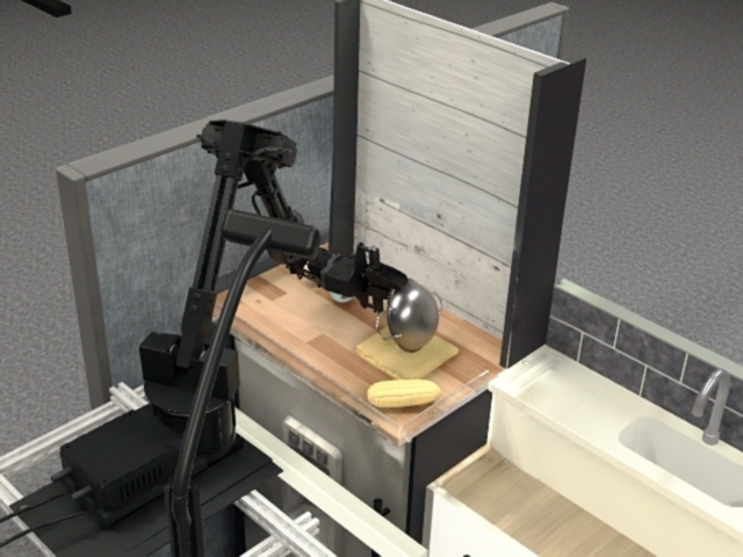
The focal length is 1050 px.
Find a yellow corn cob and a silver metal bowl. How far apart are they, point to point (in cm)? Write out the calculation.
Yellow corn cob: at (413, 397), depth ≈ 129.8 cm
Silver metal bowl: at (408, 331), depth ≈ 134.4 cm
Difference in the image plane ≈ 8.0 cm
Depth difference = 134.4 − 129.8 = 4.6 cm
Distance = √(difference in the image plane² + depth difference²) = √(8.0² + 4.6²) = 9.2 cm
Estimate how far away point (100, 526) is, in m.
1.12
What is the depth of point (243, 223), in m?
0.94
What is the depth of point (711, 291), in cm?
267.0
